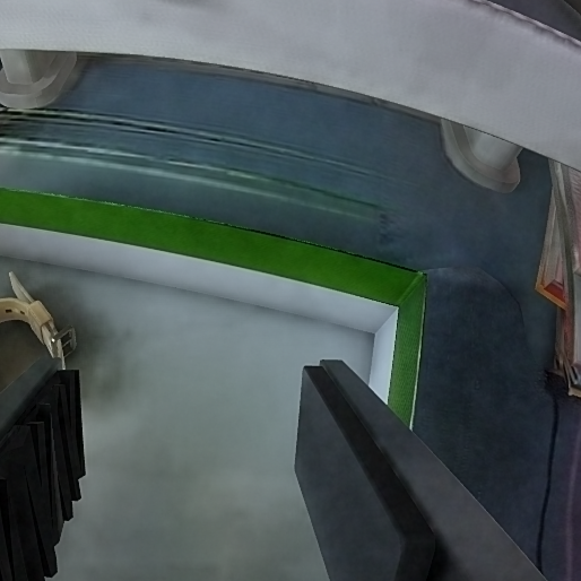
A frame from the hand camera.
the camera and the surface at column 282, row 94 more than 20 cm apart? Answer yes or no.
yes
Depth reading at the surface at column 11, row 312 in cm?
25.3
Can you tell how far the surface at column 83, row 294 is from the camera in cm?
27.9
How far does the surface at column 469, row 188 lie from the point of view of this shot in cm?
38.4
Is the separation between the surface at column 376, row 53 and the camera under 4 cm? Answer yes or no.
no
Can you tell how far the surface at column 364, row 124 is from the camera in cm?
39.5
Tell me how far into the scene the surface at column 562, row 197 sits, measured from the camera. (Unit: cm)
30.9
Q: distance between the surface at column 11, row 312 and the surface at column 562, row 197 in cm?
32.9
